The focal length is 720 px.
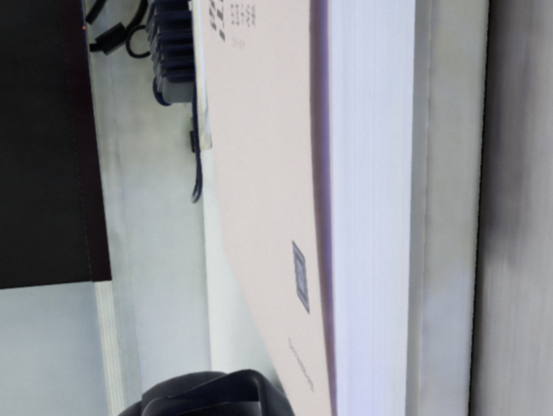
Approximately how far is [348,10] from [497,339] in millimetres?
147

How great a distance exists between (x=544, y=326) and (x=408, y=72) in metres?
0.11

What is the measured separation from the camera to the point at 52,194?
0.56m

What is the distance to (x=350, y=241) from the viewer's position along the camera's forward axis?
162 millimetres

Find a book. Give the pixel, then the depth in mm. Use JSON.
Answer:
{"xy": [349, 92], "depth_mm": 153}

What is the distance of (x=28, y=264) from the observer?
1.870ft

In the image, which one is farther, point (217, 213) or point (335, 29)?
point (217, 213)

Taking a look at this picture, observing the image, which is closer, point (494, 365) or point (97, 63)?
point (494, 365)

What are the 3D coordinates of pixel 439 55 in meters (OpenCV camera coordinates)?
(0.052, -0.048, 0.227)

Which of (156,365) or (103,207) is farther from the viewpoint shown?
(156,365)

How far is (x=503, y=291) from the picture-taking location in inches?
9.52

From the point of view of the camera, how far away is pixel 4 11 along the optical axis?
1.683ft

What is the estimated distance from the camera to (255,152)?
0.23 m

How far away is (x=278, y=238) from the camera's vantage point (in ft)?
0.69

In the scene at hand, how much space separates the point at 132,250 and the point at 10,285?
0.432 feet

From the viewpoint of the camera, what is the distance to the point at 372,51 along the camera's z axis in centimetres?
15.1

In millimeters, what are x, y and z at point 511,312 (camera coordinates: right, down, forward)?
(78, 35, 238)

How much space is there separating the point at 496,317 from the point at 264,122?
109 mm
